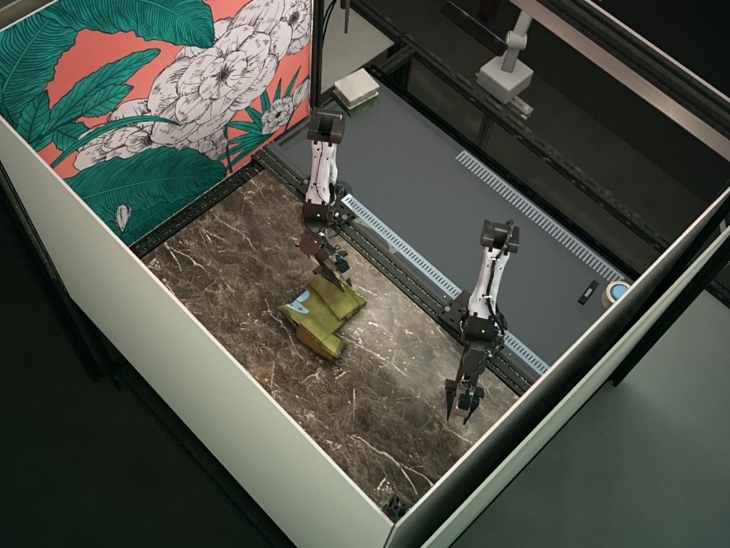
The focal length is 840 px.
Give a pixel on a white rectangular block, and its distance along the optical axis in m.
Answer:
[353,88], 2.777 m

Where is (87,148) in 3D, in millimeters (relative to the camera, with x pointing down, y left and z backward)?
(-313, 694, -2110)

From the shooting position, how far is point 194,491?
2937mm

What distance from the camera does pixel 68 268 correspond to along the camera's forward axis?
6.962ft

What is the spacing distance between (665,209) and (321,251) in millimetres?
1940

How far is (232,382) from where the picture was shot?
1.48 meters

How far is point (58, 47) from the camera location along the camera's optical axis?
1816 millimetres

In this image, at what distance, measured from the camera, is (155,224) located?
2.58 m

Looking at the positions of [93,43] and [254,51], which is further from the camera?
[254,51]

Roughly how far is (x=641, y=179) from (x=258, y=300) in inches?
80.63

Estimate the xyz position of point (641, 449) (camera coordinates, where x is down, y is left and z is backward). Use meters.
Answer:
(0.493, -0.775, -2.366)

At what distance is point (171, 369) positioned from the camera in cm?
188.9

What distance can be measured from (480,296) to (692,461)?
2.663 ft

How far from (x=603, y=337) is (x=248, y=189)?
1269 millimetres

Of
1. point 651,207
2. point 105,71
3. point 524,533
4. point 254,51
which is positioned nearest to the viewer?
point 105,71

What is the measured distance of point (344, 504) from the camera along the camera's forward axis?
1.41 m

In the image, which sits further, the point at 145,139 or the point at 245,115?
the point at 245,115

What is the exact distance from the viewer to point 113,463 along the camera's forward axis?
9.723 ft
